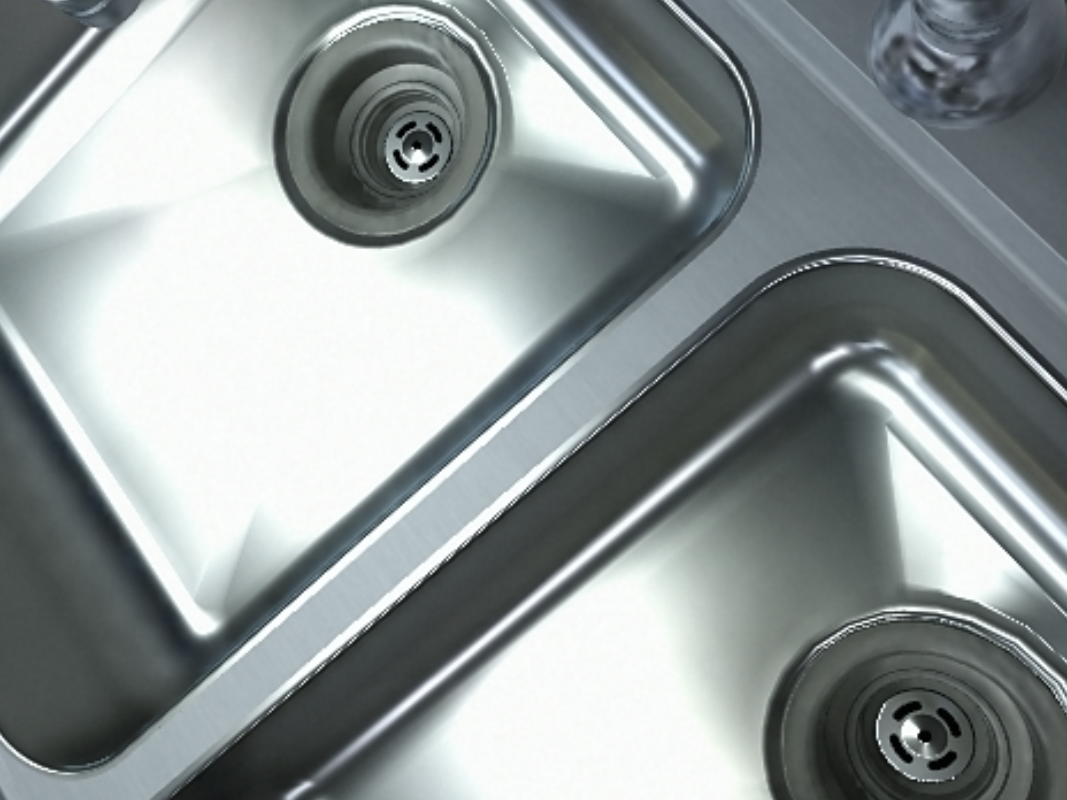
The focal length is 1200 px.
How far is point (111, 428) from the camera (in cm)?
66.8
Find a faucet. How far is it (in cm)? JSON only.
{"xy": [1001, 44], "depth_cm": 35.3}
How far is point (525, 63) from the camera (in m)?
0.595
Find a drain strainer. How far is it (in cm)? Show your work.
Position in the image: (923, 732)
Endpoints: (925, 687), (925, 783)
Apparent span = 783 − 687 = 96 px
Physical span ≈ 4.2 cm
Depth = focal length × physical span ÷ apparent span = 1200 × 4.2 ÷ 96 = 52.5 cm
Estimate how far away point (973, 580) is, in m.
0.494
